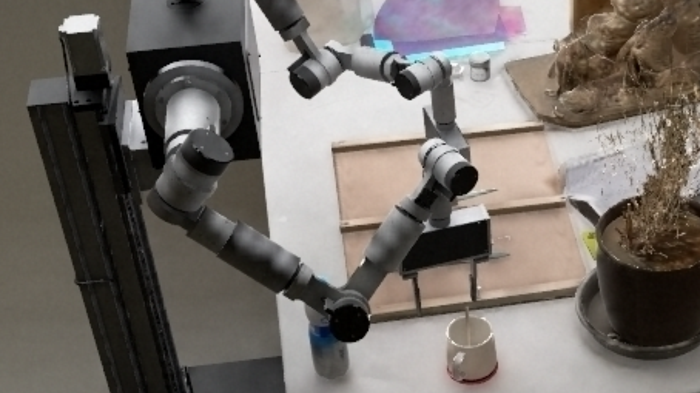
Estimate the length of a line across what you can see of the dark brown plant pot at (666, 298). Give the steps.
Actual span ≈ 49.3 cm
Edge pixels: (636, 343), (699, 78)
Apparent span = √((699 - 636)² + (343 - 78)²) = 272 px
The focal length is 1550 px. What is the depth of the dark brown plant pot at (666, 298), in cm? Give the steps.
Depth = focal length × actual span / apparent span = 1550 × 49.3 / 272 = 280.9 cm
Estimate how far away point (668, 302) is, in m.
2.70
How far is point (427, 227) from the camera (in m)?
2.54
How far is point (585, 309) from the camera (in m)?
2.86
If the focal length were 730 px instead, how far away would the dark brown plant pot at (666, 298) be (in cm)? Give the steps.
Depth = focal length × actual span / apparent span = 730 × 49.3 / 272 = 132.3 cm
